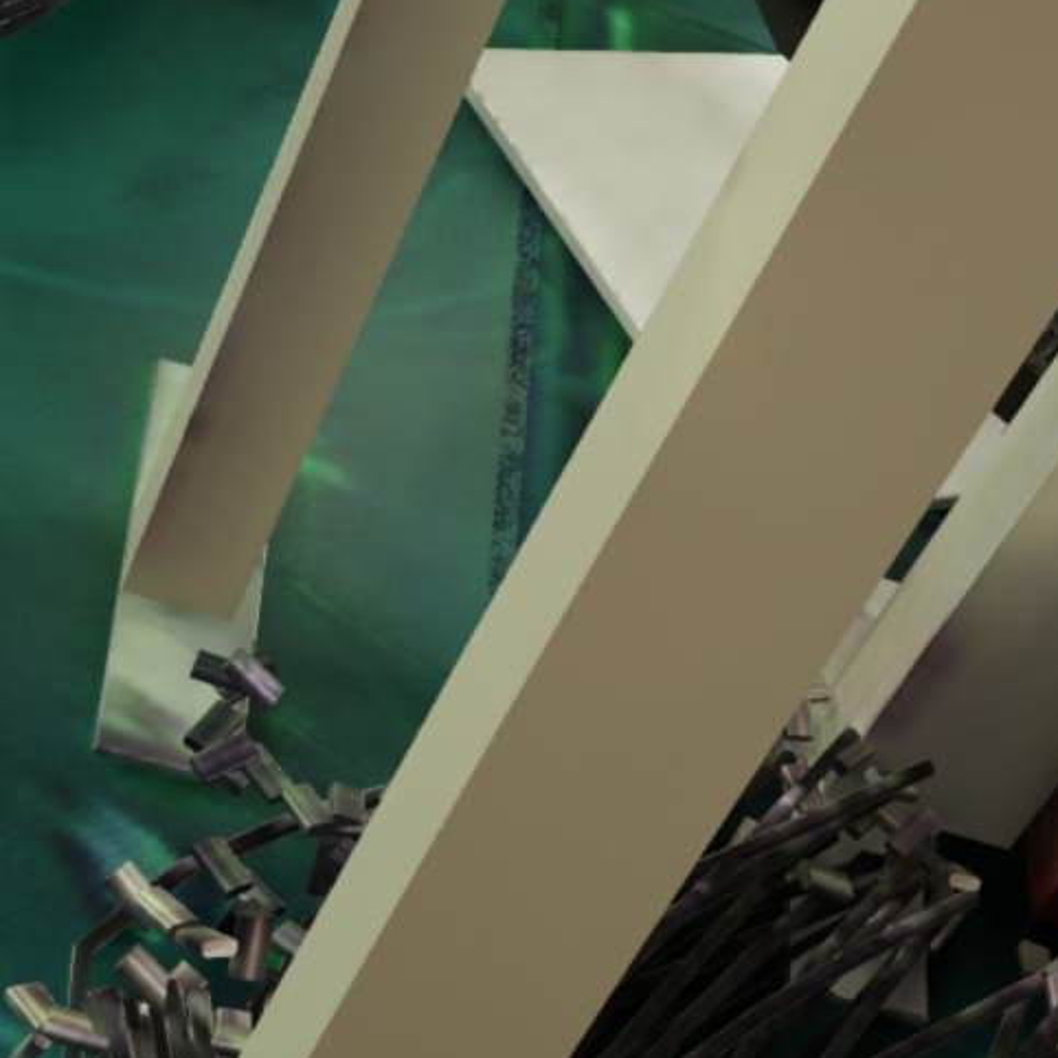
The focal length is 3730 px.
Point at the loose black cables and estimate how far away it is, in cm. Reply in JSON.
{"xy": [161, 1045], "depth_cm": 76.2}
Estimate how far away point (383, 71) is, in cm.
79.1
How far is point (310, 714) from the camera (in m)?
0.897
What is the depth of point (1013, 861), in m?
0.962
